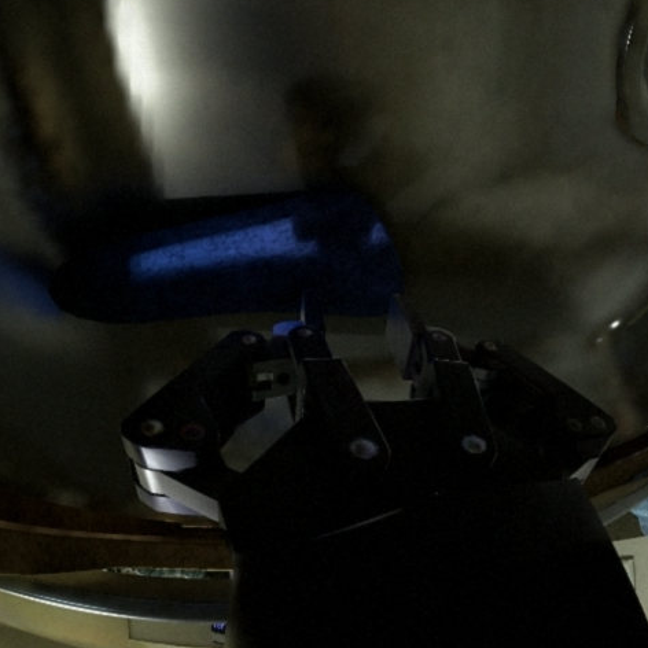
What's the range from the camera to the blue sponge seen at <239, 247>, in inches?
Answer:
5.9
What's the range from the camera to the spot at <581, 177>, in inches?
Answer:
6.4
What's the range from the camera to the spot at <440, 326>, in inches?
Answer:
10.8
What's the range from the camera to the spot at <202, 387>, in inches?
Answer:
3.8
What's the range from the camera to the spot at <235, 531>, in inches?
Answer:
2.6
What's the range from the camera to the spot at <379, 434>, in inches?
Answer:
3.2
